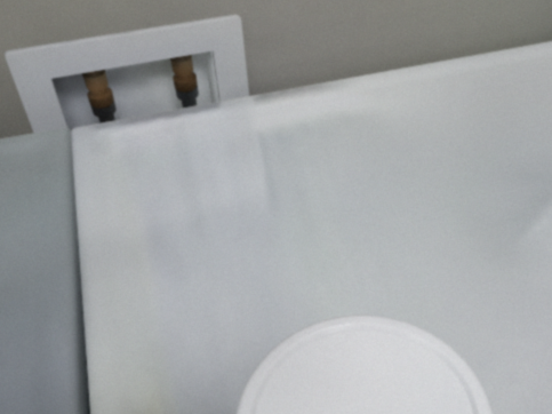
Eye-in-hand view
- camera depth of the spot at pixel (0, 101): 0.853 m
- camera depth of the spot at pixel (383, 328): 0.133 m
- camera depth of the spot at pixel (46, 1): 0.789 m
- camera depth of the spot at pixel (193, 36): 0.856 m
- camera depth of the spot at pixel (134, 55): 0.852 m
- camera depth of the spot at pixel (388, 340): 0.132 m
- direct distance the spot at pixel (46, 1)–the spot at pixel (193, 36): 0.167 m
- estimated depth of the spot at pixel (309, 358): 0.131 m
